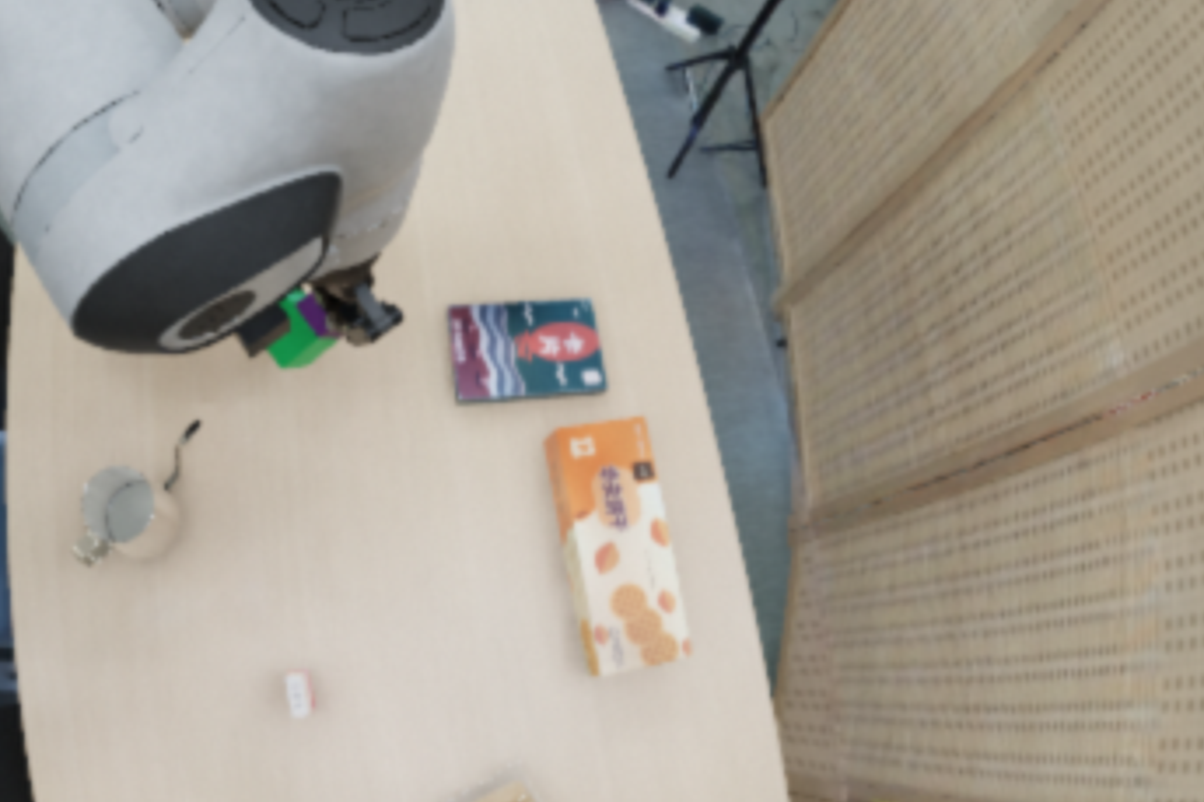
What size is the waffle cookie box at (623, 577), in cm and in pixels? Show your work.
True span: about 22.2 cm
Opposite edges: (594, 423), (640, 668)
Apparent span = sqrt((640 - 594)^2 + (668 - 423)^2) = 249 px
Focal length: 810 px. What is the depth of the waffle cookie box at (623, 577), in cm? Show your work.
Distance from the camera = focal length * true span / apparent span = 810 * 22.2 / 249 = 72.2 cm
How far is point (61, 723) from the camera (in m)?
0.58
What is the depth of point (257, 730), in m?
0.62
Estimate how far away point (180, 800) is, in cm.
58.2
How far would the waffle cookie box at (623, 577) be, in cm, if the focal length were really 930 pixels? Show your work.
Distance from the camera = focal length * true span / apparent span = 930 * 22.2 / 249 = 82.9 cm
